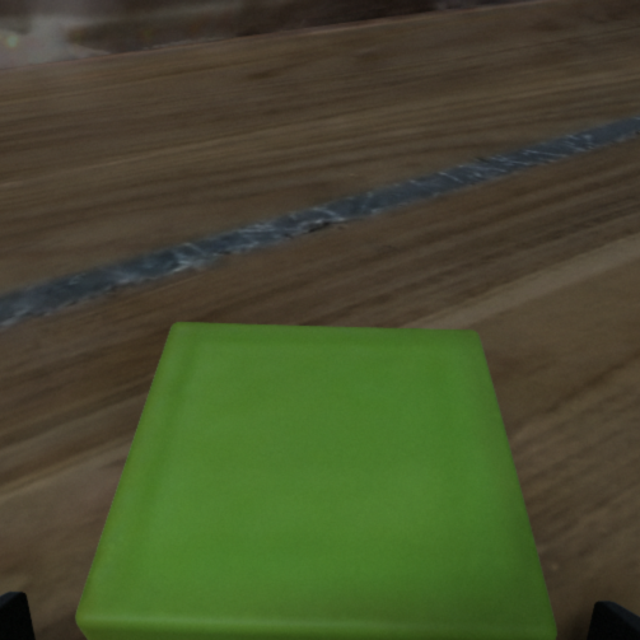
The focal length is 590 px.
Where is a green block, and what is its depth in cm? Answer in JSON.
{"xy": [311, 598], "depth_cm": 6.7}
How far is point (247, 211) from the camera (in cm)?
24.4
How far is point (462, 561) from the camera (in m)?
0.071
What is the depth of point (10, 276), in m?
0.208
